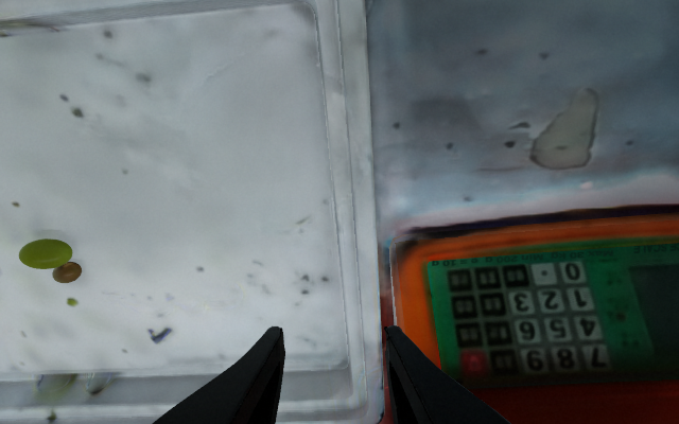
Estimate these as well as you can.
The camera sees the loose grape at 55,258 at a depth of 24.3 cm.
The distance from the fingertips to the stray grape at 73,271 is 21.0 cm.
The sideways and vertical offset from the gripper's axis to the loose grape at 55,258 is 18.3 cm left and 1.9 cm down.
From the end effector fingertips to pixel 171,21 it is 18.0 cm.
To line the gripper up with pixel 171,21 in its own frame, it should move 8.7 cm left and 11.9 cm up.
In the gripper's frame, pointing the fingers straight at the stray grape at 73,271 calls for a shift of 17.9 cm left and 3.4 cm down.
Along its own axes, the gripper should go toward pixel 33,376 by 25.0 cm left and 14.1 cm down.
